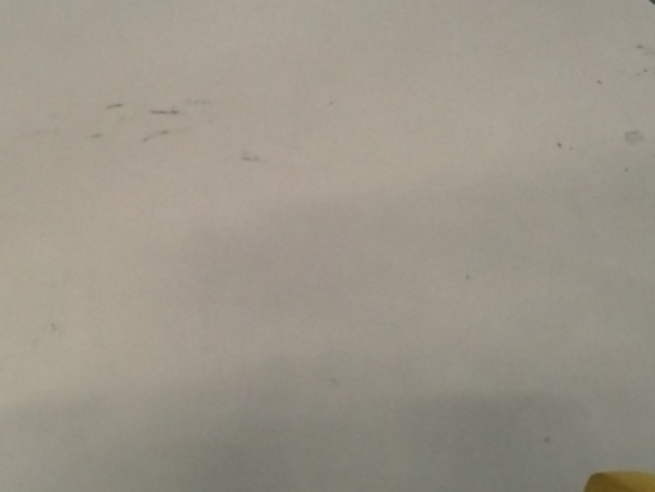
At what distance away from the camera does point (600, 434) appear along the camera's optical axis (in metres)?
0.166

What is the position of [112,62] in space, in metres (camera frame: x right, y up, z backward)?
(-0.106, 0.090, -0.297)

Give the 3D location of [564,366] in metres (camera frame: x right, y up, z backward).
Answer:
(0.063, -0.032, -0.180)

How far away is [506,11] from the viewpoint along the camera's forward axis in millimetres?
308

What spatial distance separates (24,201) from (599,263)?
202 mm

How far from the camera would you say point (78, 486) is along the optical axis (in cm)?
15.8

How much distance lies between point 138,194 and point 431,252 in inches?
4.31

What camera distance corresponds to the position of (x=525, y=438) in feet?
0.545

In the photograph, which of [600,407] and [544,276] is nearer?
[600,407]

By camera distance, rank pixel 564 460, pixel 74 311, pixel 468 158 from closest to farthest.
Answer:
pixel 564 460 → pixel 74 311 → pixel 468 158

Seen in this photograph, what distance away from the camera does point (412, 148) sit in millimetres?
243

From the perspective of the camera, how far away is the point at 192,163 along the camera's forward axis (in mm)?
243

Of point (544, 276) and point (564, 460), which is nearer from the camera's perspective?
point (564, 460)

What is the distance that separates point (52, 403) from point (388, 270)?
109 mm

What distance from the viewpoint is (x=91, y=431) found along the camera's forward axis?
0.551 feet

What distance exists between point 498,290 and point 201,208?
0.104m

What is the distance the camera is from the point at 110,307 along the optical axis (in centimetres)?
19.6

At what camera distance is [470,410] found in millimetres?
171

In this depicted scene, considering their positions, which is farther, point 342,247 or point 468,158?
point 468,158

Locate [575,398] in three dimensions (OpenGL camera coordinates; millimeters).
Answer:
(63, -39, -173)

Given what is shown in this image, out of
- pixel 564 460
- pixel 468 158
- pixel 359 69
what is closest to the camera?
pixel 564 460

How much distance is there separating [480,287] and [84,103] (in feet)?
0.624
